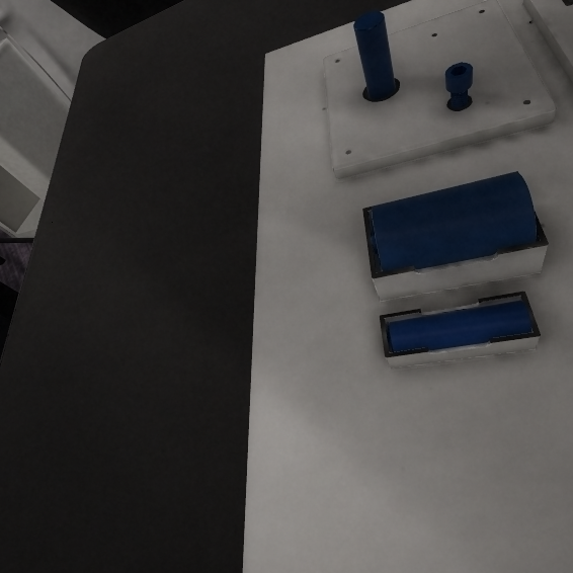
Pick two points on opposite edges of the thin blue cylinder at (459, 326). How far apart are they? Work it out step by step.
True size ~ 1.4 cm
Edges: (457, 310), (462, 346)
Size in the image = sqrt((462 - 457)**2 + (346 - 310)**2) = 36 px
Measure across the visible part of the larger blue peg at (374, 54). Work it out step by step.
True size ~ 1.6 cm
Edges: (360, 57), (390, 52)
Size in the image = sqrt((390 - 360)**2 + (57 - 52)**2) = 30 px
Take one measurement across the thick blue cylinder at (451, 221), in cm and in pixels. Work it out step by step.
True size ~ 3.0 cm
Edges: (444, 189), (461, 261)
Size in the image = sqrt((461 - 444)**2 + (261 - 189)**2) = 74 px
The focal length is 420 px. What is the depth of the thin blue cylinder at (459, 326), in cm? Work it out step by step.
Depth = focal length * true size / size in the image = 420 * 1.4 / 36 = 16.3 cm
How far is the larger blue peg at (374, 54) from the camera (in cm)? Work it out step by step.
Depth = focal length * true size / size in the image = 420 * 1.6 / 30 = 22.4 cm
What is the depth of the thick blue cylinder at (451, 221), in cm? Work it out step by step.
Depth = focal length * true size / size in the image = 420 * 3.0 / 74 = 17.0 cm
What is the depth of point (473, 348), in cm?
15.6
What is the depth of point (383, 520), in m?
0.146
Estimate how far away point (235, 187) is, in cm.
27.5
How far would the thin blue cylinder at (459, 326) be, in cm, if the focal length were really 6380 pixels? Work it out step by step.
Depth = focal length * true size / size in the image = 6380 * 1.4 / 36 = 248.1 cm
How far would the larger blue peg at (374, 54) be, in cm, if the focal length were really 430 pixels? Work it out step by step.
Depth = focal length * true size / size in the image = 430 * 1.6 / 30 = 22.9 cm
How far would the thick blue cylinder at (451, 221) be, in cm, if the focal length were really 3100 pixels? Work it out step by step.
Depth = focal length * true size / size in the image = 3100 * 3.0 / 74 = 125.7 cm
